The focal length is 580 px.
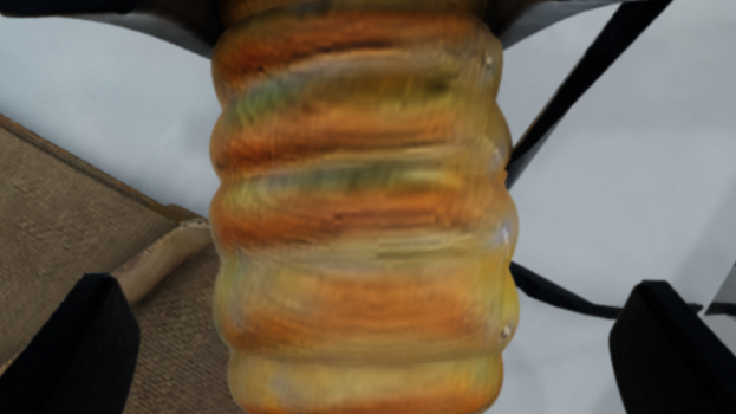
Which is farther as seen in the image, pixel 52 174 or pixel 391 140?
pixel 52 174

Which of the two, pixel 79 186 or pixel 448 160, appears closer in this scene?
pixel 448 160

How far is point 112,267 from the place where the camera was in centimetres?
25.6

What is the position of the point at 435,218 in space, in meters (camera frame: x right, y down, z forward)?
(0.013, 0.002, 0.109)

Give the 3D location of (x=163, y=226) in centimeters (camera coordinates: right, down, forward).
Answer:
(-9.1, 0.9, 25.7)

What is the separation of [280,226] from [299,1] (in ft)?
0.148

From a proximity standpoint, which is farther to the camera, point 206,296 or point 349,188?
point 206,296

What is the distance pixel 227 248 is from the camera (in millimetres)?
119

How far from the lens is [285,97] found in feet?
0.371

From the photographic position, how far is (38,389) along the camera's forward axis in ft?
0.292

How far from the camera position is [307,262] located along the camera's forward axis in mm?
111

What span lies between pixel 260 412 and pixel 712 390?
0.261 feet

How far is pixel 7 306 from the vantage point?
256 millimetres

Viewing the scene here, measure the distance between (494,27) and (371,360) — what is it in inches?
2.78

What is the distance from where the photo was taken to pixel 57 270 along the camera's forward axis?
0.842 ft

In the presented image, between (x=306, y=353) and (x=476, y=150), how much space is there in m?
0.051

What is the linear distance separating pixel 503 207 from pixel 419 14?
0.135ft

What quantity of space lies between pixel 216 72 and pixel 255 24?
0.049 ft

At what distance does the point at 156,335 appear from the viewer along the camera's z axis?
253 mm

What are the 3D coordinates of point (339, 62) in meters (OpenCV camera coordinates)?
(-0.006, -0.028, 0.113)

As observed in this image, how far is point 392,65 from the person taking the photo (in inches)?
4.45
